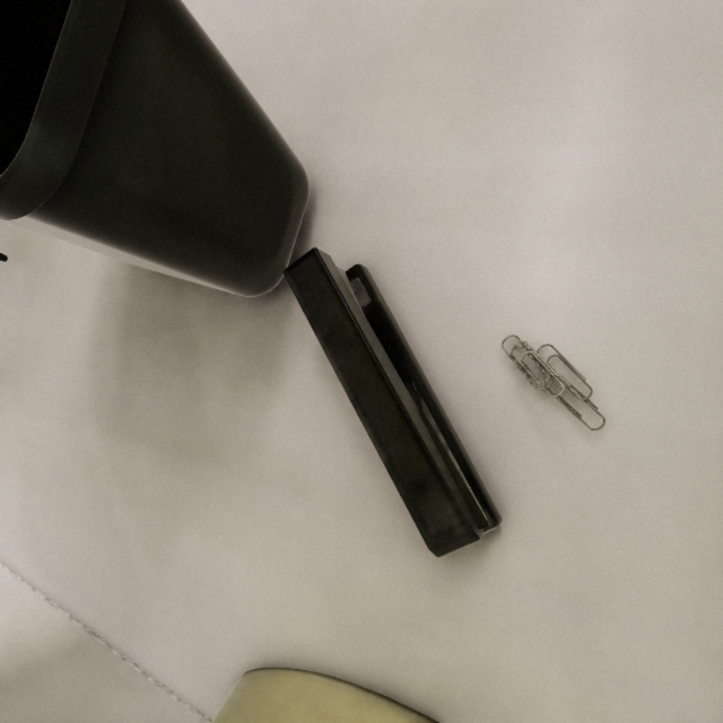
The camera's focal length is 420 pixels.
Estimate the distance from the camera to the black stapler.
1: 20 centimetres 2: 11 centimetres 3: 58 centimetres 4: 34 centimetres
1: 20 centimetres
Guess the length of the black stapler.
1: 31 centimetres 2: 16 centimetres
2: 16 centimetres
